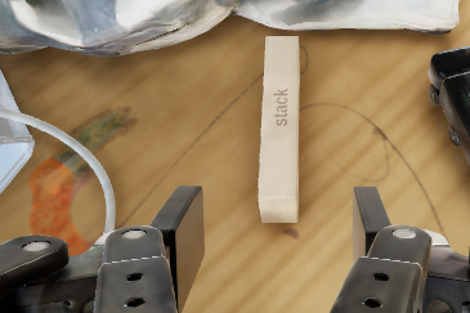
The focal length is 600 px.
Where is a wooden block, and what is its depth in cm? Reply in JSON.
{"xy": [282, 186], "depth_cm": 21.7}
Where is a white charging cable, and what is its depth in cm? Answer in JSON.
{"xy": [98, 166], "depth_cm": 24.2}
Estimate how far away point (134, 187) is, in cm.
24.4
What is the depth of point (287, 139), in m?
0.227
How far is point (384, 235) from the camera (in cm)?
12.6
